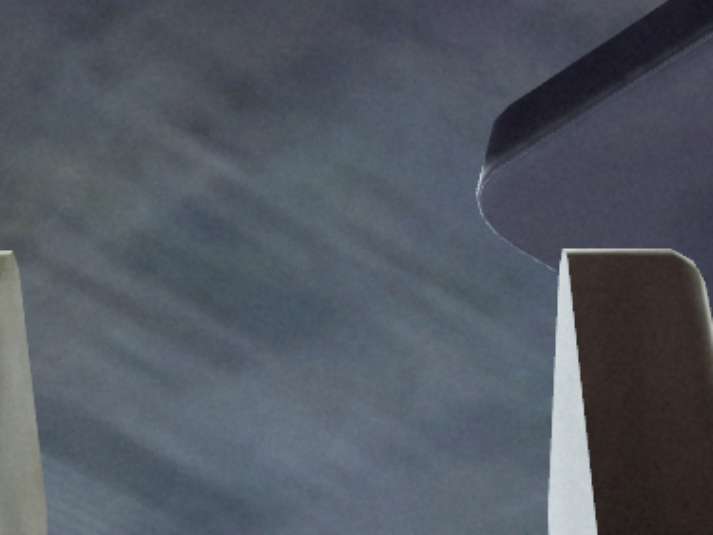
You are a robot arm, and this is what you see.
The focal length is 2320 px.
distance camera the point at column 622, row 266
Measure in inches. Leave out the unit.
4.2

Give me the depth of the point at column 4, row 501. Measure in inches. Leave out the unit.
4.2

Tell me how far into the scene the point at column 683, row 433 sits, measured from the camera. Measure in inches. Leave out the unit.
3.8

Is the point at column 585, row 461 less than 2 inches out from the lens? Answer yes or no.
No.

The point at column 683, row 433 to the point at column 4, row 501, how far (inches)? Leave out the unit.
1.3

Please estimate how far the point at column 575, row 456 lies from the point at column 638, row 427. Measure in inches. Leave out the unit.
0.2

Length of the straight line joining the point at column 585, row 461 and the point at column 622, row 266 (inches)? Leave out the unit.
0.5

